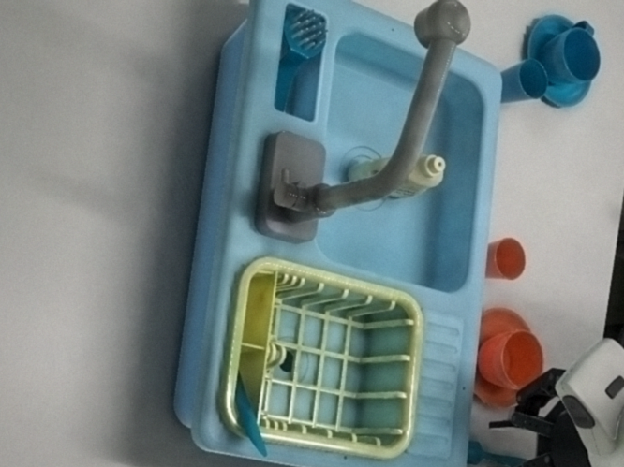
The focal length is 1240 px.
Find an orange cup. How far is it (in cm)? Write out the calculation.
Position in the image: (510, 362)
Edge pixels: (482, 375), (541, 346)
Apparent size = sqrt((541 - 482)**2 + (375 - 346)**2) = 66 px
True size ~ 6.5 cm
Distance from the camera = focal length * true size / apparent size = 1240 * 6.5 / 66 = 122.1 cm
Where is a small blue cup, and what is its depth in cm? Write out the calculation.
Position in the image: (530, 80)
Edge pixels: (519, 61), (525, 101)
Apparent size = sqrt((525 - 519)**2 + (101 - 61)**2) = 40 px
True size ~ 3.9 cm
Distance from the camera = focal length * true size / apparent size = 1240 * 3.9 / 40 = 120.9 cm
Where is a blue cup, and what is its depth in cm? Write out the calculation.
Position in the image: (568, 64)
Edge pixels: (560, 33), (584, 83)
Apparent size = sqrt((584 - 560)**2 + (83 - 33)**2) = 55 px
True size ~ 5.6 cm
Distance from the camera = focal length * true size / apparent size = 1240 * 5.6 / 55 = 126.3 cm
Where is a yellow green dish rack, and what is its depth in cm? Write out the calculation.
Position in the image: (249, 329)
Edge pixels: (309, 448), (336, 274)
Apparent size = sqrt((336 - 309)**2 + (448 - 274)**2) = 176 px
True size ~ 14.1 cm
Distance from the camera = focal length * true size / apparent size = 1240 * 14.1 / 176 = 99.3 cm
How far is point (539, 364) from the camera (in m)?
1.224
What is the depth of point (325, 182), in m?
1.081
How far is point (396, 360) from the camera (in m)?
1.046
